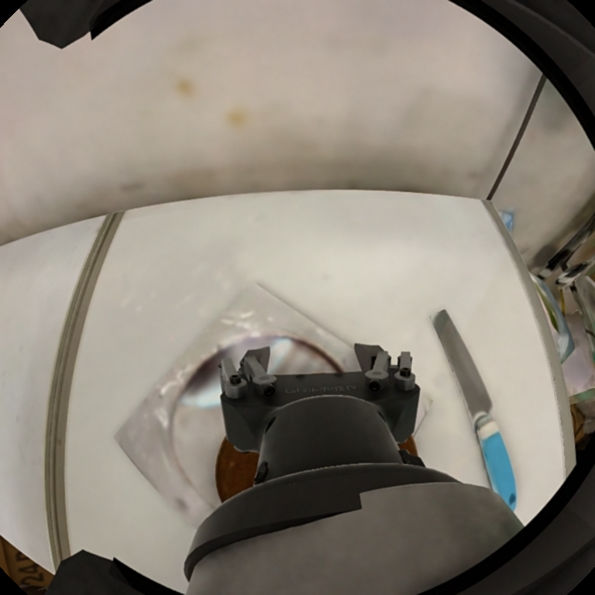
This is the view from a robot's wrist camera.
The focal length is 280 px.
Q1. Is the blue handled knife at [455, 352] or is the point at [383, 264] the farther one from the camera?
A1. the point at [383, 264]

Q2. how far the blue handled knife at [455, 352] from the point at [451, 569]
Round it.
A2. 10 inches

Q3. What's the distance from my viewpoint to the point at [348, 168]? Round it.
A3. 15 inches

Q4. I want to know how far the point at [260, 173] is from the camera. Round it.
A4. 15 inches

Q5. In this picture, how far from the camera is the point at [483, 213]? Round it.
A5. 13 inches

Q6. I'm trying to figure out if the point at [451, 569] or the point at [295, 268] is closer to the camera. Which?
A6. the point at [451, 569]

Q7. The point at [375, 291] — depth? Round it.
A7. 11 inches

